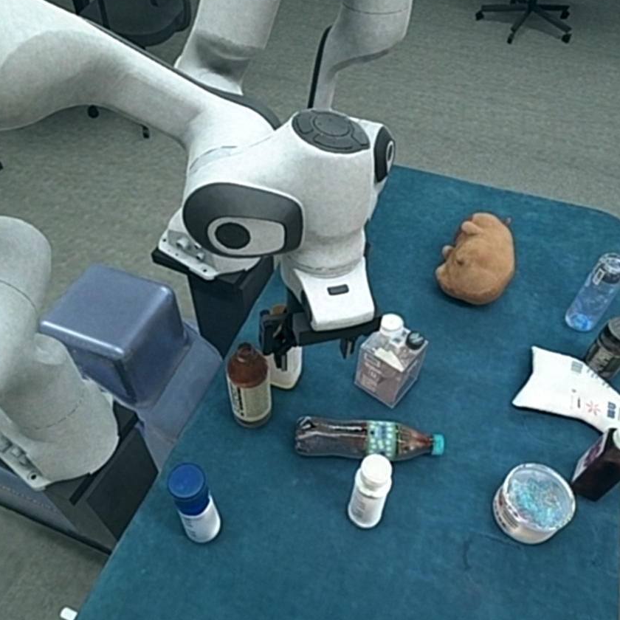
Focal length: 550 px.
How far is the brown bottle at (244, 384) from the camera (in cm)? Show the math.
Actual size ≈ 6.3 cm
Edges: (228, 386), (269, 382)
Apparent size = √((269 - 228)² + (386 - 382)²) = 41 px
Depth = focal length × actual size / apparent size = 550 × 6.3 / 41 = 84.5 cm
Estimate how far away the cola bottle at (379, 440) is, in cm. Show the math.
Actual size ≈ 22.0 cm
Edges: (296, 434), (433, 444)
Apparent size = √((433 - 296)² + (444 - 434)²) = 137 px
Depth = focal length × actual size / apparent size = 550 × 22.0 / 137 = 88.3 cm
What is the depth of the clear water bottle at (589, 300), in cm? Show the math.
Actual size ≈ 5.7 cm
Edges: (578, 293), (605, 310)
Apparent size = √((605 - 578)² + (310 - 293)²) = 32 px
Depth = focal length × actual size / apparent size = 550 × 5.7 / 32 = 98.0 cm
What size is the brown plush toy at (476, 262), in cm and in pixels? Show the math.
Actual size ≈ 19.1 cm
Edges: (465, 301), (491, 214)
Apparent size = √((491 - 465)² + (301 - 214)²) = 91 px
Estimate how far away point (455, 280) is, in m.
1.061
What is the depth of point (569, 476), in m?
0.893
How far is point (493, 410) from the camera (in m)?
0.967
